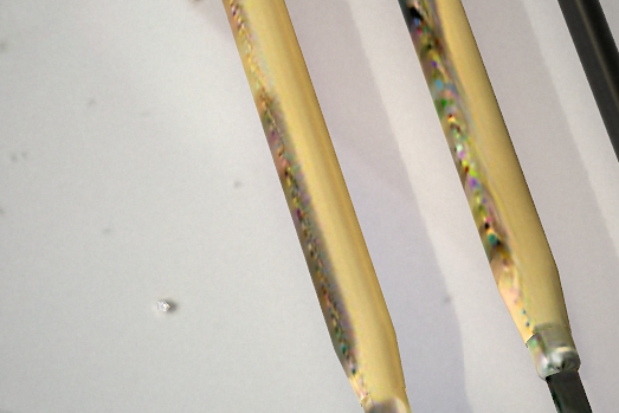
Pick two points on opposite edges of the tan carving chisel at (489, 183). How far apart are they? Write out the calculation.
Real size: about 1.3 cm
Endpoints: (464, 192), (523, 171)
Size in pixels = sqrt((523 - 464)^2 + (192 - 171)^2) = 63 px
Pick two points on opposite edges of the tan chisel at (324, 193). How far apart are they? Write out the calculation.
Real size: about 1.2 cm
Endpoints: (287, 206), (346, 186)
Size in pixels = sqrt((346 - 287)^2 + (206 - 186)^2) = 62 px
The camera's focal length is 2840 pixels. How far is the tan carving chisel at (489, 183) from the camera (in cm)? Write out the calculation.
Depth = focal length * real size / size in pixels = 2840 * 1.3 / 63 = 58.6 cm
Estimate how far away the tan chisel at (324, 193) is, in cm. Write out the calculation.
Depth = focal length * real size / size in pixels = 2840 * 1.2 / 62 = 55.0 cm
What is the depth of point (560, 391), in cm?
55.1
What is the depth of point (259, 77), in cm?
57.9
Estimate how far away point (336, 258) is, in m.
0.558
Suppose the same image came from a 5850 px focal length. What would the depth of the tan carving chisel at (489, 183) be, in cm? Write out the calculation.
Depth = focal length * real size / size in pixels = 5850 * 1.3 / 63 = 120.7 cm
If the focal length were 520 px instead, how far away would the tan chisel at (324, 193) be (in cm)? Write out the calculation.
Depth = focal length * real size / size in pixels = 520 * 1.2 / 62 = 10.1 cm
